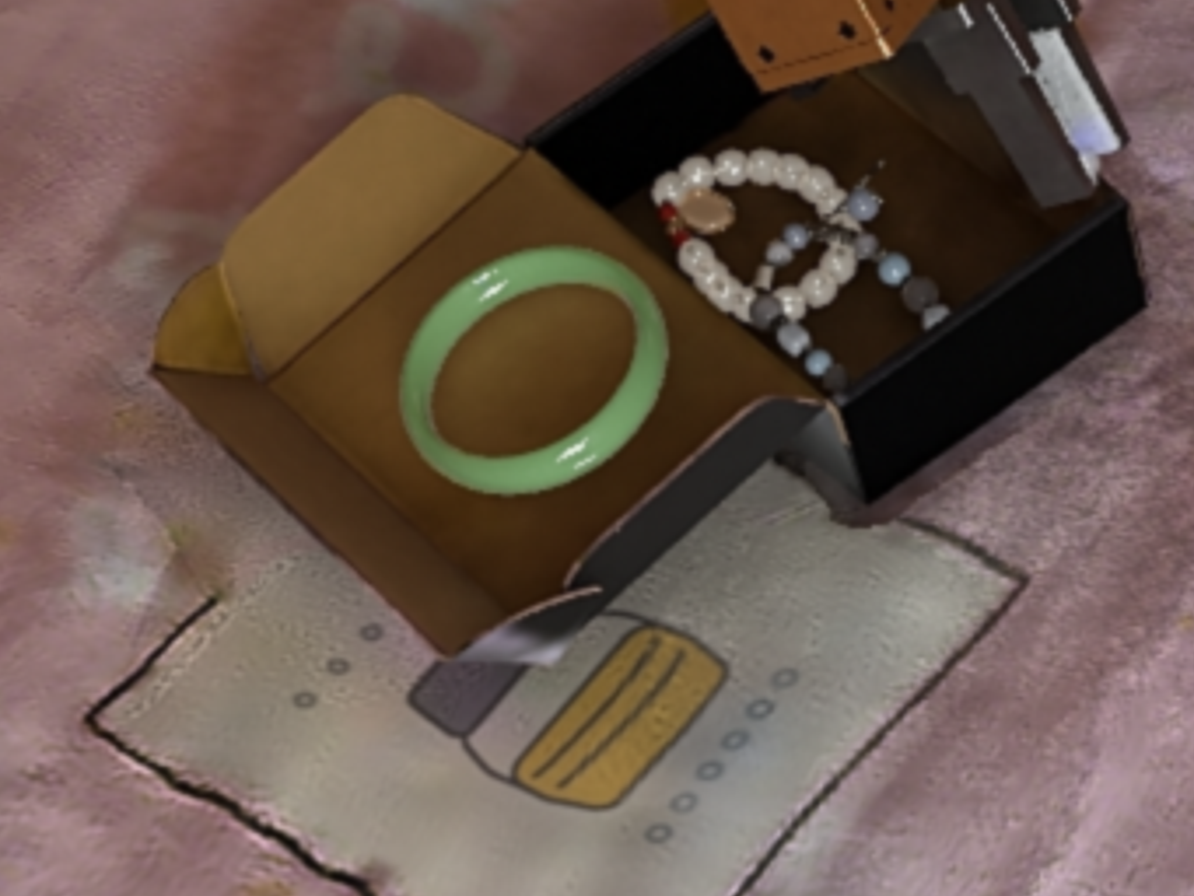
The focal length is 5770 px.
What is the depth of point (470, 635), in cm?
151.6
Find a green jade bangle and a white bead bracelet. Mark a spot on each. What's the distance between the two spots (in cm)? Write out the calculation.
Green jade bangle: pixel (421, 365), depth ≈ 158.1 cm
White bead bracelet: pixel (761, 166), depth ≈ 164.9 cm
Difference across the image ≈ 10.9 cm
Depth difference = 164.9 − 158.1 = 6.8 cm
Distance = √(difference across the image² + depth difference²) = √(10.9² + 6.8²) = 12.8 cm
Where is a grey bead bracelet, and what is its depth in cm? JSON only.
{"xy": [922, 292], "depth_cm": 160.6}
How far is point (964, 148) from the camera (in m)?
1.65
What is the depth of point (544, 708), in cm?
152.1
